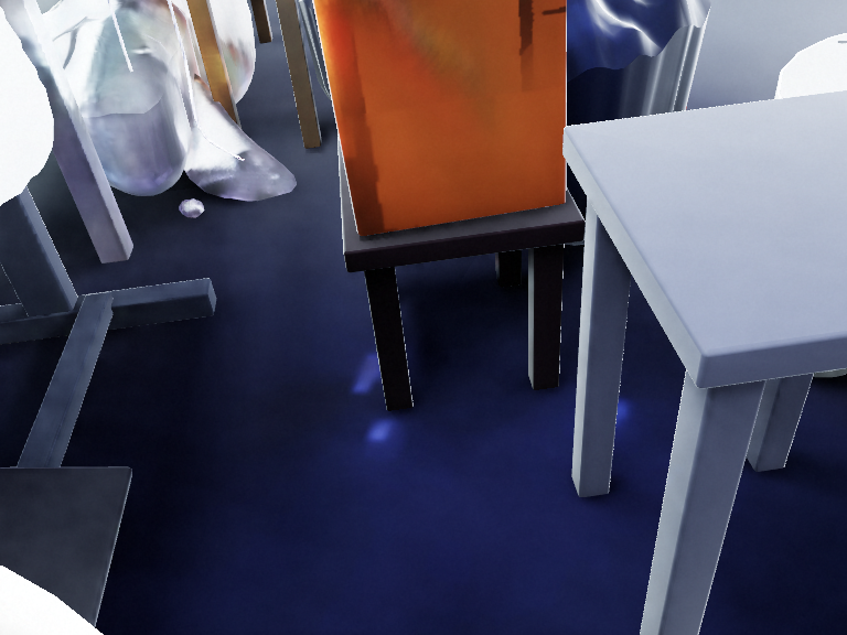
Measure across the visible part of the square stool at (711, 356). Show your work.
Physical span ≈ 35.8 cm
Endpoints: (704, 108), (718, 559)
Span in the image = sqrt((718 - 704)^2 + (559 - 108)^2) = 451 px
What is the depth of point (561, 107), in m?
0.792
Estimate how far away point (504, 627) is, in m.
0.762
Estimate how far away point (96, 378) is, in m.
1.118
